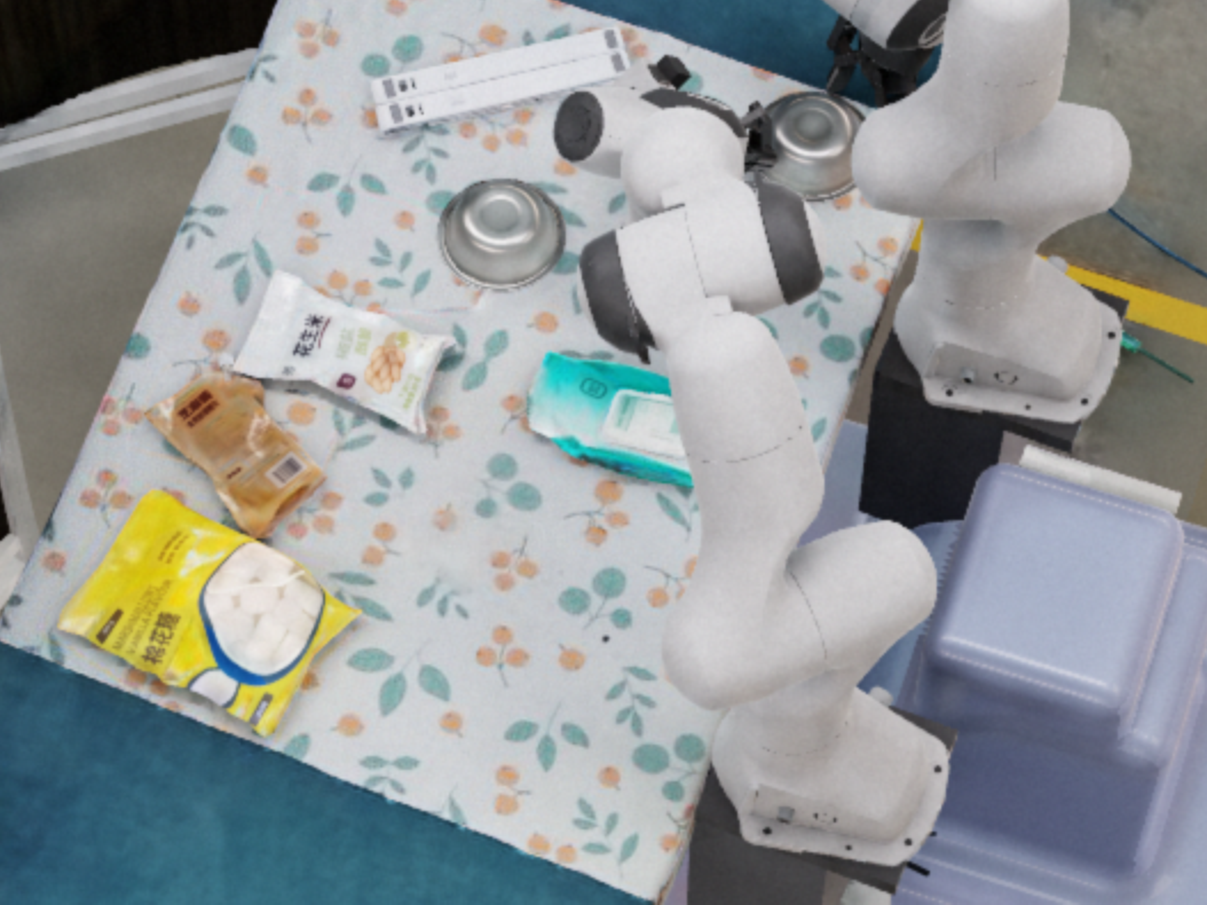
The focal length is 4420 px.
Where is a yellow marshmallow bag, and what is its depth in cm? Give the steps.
Pixel: (170, 608)
Opposite edges: (173, 684), (250, 538)
Span in the image = sqrt((250 - 173)^2 + (684 - 538)^2) = 165 px
Real span: about 16.4 cm
Depth = focal length * real span / span in the image = 4420 * 16.4 / 165 = 439.3 cm
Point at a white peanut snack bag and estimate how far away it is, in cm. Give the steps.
Pixel: (349, 358)
Opposite edges: (256, 320), (430, 381)
Span in the image = sqrt((430 - 256)^2 + (381 - 320)^2) = 184 px
Real span: about 19.0 cm
Depth = focal length * real span / span in the image = 4420 * 19.0 / 184 = 456.4 cm
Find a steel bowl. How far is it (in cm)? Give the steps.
Pixel: (500, 225)
Opposite edges: (438, 235), (565, 235)
Span in the image = 565 - 438 = 127 px
Real span: about 13.0 cm
Depth = focal length * real span / span in the image = 4420 * 13.0 / 127 = 452.4 cm
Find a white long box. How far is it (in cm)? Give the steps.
Pixel: (500, 72)
Opposite edges: (375, 109), (627, 53)
Span in the image = sqrt((627 - 375)^2 + (109 - 53)^2) = 258 px
Real span: about 26.7 cm
Depth = focal length * real span / span in the image = 4420 * 26.7 / 258 = 457.4 cm
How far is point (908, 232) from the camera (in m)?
4.486
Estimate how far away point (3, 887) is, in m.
4.209
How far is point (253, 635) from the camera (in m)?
4.264
